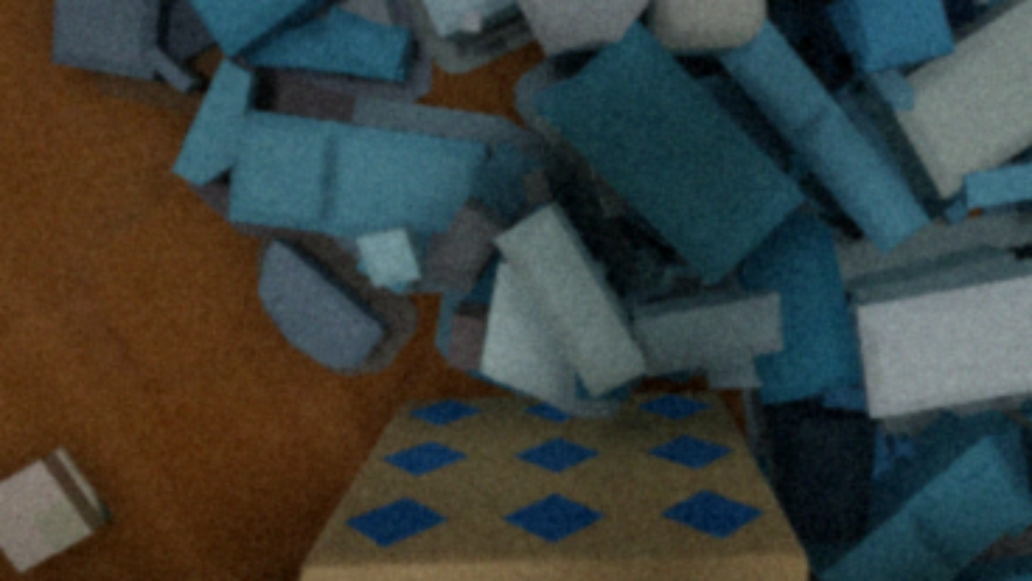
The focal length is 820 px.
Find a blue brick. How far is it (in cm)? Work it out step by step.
Position in the image: (615, 94)
Edges: (588, 64), (760, 241)
Size in pixels = sqrt((760 - 588)**2 + (241 - 64)**2) = 247 px
Actual size ~ 3.3 cm
Depth = focal length * actual size / size in pixels = 820 * 3.3 / 247 = 11.0 cm
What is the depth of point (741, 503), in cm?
9.8
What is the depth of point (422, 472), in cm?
11.0
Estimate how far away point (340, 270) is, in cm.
13.7
